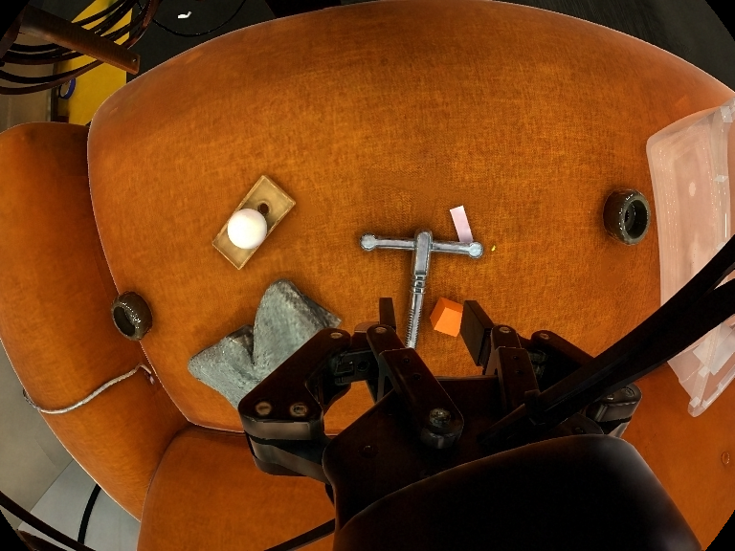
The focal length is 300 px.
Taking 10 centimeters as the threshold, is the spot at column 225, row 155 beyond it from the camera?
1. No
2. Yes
2
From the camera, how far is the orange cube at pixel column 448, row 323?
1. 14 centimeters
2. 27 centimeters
2
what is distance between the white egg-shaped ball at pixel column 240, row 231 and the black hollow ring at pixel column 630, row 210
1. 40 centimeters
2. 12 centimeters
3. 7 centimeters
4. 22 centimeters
1
